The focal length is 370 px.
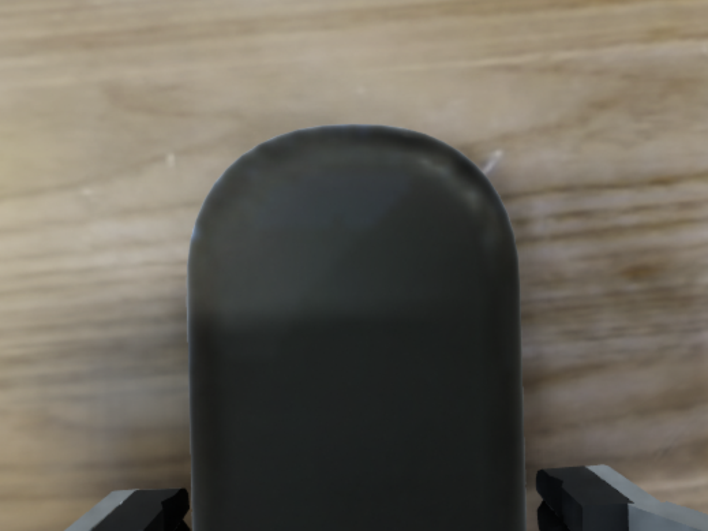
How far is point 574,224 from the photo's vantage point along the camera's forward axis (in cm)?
9.8

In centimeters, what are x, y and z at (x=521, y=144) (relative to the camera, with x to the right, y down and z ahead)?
(4.5, -3.2, 9.9)

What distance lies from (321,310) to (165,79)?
0.262 feet

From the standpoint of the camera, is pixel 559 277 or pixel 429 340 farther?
pixel 559 277

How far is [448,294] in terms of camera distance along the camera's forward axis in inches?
2.43

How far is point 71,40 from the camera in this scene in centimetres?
10.1

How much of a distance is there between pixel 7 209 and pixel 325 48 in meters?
0.09

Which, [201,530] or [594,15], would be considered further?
[594,15]

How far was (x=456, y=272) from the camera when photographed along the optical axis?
6.2 centimetres

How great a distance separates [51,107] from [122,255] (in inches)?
1.65

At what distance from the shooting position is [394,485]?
0.196 feet

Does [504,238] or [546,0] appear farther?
[546,0]

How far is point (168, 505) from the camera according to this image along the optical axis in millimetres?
73

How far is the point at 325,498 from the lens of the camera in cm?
6.0

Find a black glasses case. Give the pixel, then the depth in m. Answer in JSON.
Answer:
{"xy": [333, 264], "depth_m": 0.062}

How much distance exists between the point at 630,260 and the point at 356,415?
0.09 m

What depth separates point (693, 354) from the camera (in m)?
0.10

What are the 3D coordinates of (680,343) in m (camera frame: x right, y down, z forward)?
(0.088, 0.021, 0.096)
